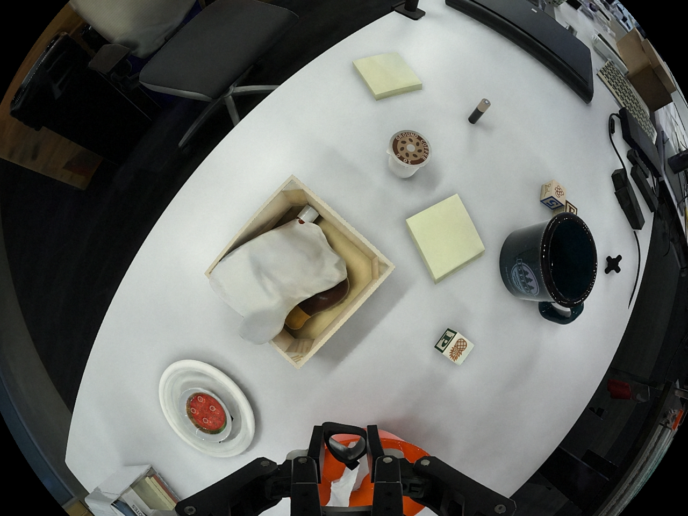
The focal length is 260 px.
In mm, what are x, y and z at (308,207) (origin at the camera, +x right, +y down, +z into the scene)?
(-38, -54, 275)

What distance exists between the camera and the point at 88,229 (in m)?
1.084

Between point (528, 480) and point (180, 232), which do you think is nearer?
point (180, 232)

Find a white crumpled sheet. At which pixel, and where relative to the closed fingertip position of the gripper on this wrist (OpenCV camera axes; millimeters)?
(270,271), offset (-73, -106, 102)

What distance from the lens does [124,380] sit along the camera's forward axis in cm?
27.8

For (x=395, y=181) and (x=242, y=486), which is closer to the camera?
(x=242, y=486)

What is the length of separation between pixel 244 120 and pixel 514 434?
612 mm

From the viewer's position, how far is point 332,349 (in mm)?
285

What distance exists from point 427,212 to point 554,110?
1.214ft

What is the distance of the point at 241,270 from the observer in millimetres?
231

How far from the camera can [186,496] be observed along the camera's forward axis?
261 mm

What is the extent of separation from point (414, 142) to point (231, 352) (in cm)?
32.4

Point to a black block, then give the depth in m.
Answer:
(631, 206), 0.281 m

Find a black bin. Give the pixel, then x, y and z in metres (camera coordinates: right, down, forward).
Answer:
[111,137], at (-1.309, -0.679, 0.928)

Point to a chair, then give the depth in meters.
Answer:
(230,33), 0.577 meters

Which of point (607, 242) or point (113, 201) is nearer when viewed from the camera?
point (607, 242)

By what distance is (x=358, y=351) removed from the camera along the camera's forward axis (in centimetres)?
28.5

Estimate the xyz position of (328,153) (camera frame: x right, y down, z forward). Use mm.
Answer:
(-19, -129, 303)

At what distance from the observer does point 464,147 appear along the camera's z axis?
1.001ft

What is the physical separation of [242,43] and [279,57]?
0.774 metres

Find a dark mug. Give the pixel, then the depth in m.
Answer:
[539, 270], 0.210 m

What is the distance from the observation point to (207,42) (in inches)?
22.68
